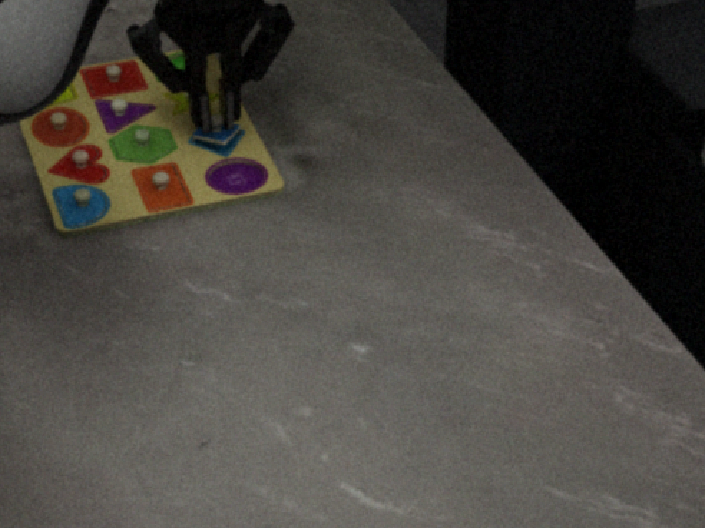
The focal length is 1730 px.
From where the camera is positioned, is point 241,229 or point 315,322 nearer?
point 315,322

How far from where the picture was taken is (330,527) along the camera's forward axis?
1073 mm

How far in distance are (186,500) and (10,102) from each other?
0.29 m

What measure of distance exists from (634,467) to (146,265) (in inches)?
15.46

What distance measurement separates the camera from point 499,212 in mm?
1329

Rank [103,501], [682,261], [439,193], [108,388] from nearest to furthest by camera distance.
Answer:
1. [103,501]
2. [108,388]
3. [439,193]
4. [682,261]

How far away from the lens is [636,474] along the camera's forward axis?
1.11 metres

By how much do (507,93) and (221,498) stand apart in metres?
0.74

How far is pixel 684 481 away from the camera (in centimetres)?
110.5

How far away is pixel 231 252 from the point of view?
4.229ft

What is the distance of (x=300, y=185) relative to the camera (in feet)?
4.45

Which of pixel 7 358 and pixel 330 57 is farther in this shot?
pixel 330 57

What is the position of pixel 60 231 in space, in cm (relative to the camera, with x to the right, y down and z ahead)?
(-21.9, -2.5, 130.0)

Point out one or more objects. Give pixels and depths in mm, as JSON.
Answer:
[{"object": "puzzle board", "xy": [214, 176], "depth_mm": 1359}]

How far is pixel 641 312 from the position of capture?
1236 mm

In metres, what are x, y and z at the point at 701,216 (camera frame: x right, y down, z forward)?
(0.280, -0.038, 1.388)

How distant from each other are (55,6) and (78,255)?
0.38 meters

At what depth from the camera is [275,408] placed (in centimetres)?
115.7
